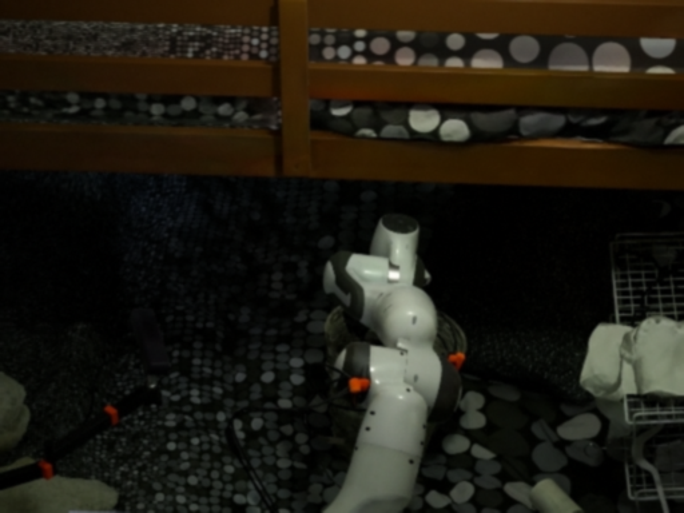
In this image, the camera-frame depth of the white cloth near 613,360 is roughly 4.0 metres.
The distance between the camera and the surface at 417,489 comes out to 4.2 metres.
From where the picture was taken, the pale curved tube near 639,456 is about 4.1 metres away.
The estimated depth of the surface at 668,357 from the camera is 3.9 metres.
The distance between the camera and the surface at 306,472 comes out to 4.3 metres.
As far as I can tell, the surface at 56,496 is 4.1 metres from the camera.
